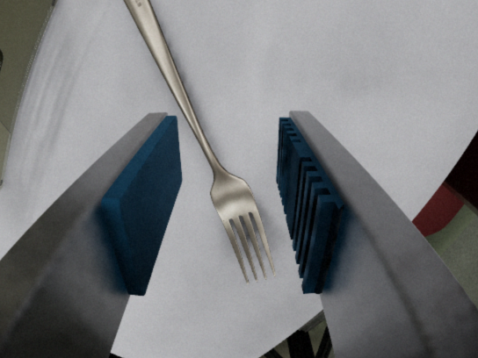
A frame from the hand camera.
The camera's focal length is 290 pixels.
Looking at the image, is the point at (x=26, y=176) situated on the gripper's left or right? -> Left.
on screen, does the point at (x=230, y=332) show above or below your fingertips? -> In the image, the point at (x=230, y=332) is below the fingertips.
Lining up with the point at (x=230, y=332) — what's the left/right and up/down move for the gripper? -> Just 0 inches to the right and 8 inches down.
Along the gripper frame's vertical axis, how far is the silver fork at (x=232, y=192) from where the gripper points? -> The TCP, moving up or down in the gripper's own frame to center on the silver fork at (x=232, y=192), needs to go 2 inches down.
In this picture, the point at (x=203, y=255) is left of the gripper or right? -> Should be left.
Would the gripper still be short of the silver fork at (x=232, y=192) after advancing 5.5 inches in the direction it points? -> no
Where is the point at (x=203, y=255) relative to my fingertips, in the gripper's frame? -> In the gripper frame, the offset from the fingertips to the point at (x=203, y=255) is 1 inch to the left, 4 inches down and 3 inches forward.
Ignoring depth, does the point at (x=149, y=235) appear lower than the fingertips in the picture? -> Yes.
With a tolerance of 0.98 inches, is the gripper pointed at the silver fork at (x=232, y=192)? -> no
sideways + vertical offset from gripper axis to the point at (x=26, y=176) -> Aligning the claw with the point at (x=26, y=176) in gripper coordinates takes 5 inches to the left and 2 inches down.
